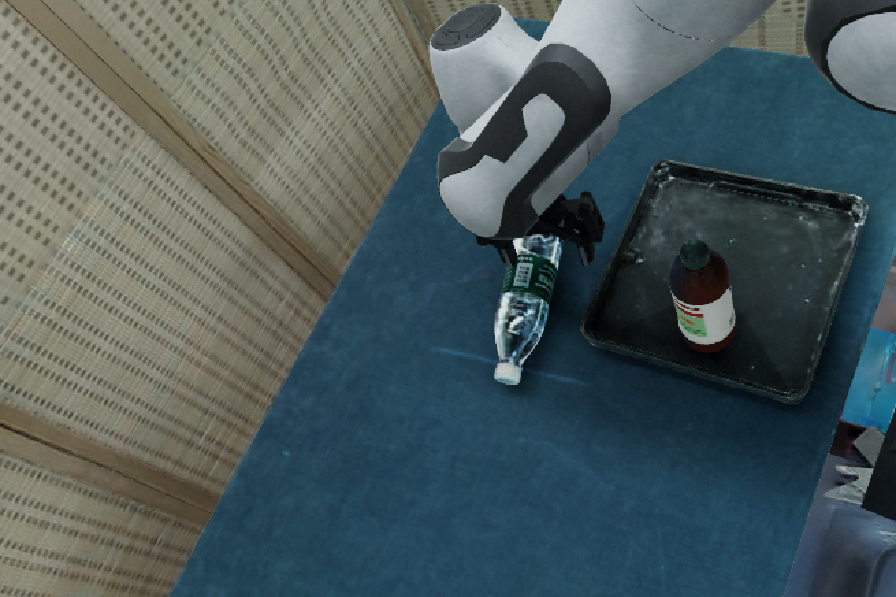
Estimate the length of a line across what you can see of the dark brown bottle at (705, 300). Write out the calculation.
Real size ≈ 6.2 cm
Opposite edges: (675, 306), (731, 296)
Size in the image = √((731 - 675)² + (306 - 296)²) = 57 px
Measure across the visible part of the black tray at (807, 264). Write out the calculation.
Real size ≈ 28.1 cm
Opposite edges: (619, 239), (836, 304)
Size in the image = √((836 - 619)² + (304 - 239)²) = 227 px
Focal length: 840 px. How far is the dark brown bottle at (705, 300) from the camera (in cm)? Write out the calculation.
Depth = focal length · real size / size in the image = 840 · 6.2 / 57 = 91.4 cm
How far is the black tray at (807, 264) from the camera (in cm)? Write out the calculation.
Depth = focal length · real size / size in the image = 840 · 28.1 / 227 = 104.0 cm
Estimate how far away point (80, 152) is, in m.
1.159
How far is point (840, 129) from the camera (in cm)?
110.5
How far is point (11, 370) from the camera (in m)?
1.162
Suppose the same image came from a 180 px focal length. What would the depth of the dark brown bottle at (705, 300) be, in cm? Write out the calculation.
Depth = focal length · real size / size in the image = 180 · 6.2 / 57 = 19.6 cm
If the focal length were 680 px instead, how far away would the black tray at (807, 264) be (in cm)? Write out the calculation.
Depth = focal length · real size / size in the image = 680 · 28.1 / 227 = 84.2 cm
